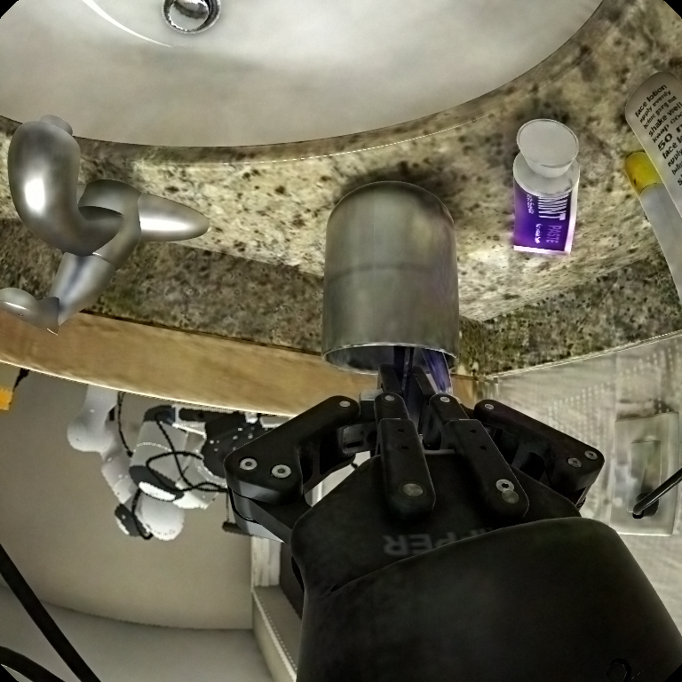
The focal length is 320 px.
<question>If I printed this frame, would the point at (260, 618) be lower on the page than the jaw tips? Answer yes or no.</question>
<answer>Yes</answer>
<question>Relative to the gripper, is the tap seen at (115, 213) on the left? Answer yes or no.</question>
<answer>Yes</answer>
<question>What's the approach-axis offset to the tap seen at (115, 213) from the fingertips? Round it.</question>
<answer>Approx. 3 centimetres</answer>
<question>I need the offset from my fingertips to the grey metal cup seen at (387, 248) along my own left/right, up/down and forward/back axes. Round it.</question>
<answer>1 centimetre to the left, then 7 centimetres up, then 1 centimetre forward</answer>
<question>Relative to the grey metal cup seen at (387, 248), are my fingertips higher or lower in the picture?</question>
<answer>Lower</answer>
